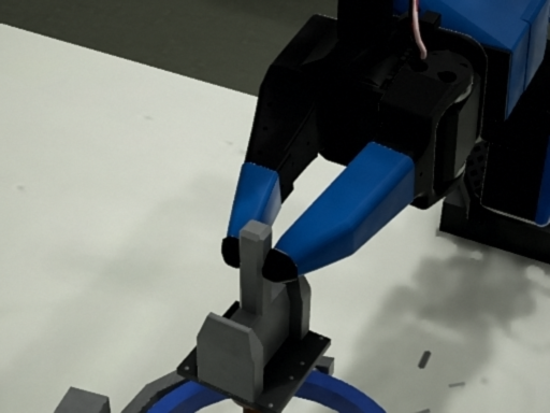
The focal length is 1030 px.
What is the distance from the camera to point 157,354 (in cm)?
57.0

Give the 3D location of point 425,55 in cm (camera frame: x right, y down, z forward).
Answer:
(4.7, -4.7, 32.3)

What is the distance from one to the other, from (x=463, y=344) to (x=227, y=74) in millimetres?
1728

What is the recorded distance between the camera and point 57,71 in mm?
812

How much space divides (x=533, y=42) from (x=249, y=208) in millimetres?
121

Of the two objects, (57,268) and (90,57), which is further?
(90,57)

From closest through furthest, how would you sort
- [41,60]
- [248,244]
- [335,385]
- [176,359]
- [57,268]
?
1. [248,244]
2. [335,385]
3. [176,359]
4. [57,268]
5. [41,60]

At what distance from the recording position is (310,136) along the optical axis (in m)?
0.336

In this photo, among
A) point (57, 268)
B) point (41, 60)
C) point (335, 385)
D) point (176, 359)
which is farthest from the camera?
point (41, 60)

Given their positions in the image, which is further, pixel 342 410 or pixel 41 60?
pixel 41 60

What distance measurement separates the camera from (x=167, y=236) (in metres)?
0.651

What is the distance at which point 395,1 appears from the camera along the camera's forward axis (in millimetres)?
357

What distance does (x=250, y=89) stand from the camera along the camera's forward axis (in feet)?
7.231

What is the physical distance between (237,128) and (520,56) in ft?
1.369

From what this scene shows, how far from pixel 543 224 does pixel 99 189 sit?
28.9cm

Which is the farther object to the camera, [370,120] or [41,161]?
[41,161]

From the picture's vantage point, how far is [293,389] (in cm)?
31.5

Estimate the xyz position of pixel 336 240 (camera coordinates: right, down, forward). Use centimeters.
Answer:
(1.8, 1.0, 30.1)

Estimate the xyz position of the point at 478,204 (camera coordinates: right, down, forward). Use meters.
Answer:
(0.123, -0.001, 0.627)

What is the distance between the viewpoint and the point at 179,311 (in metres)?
0.597

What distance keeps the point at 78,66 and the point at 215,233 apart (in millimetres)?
240

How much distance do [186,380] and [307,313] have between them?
0.090 meters

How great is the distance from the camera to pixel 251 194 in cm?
31.1
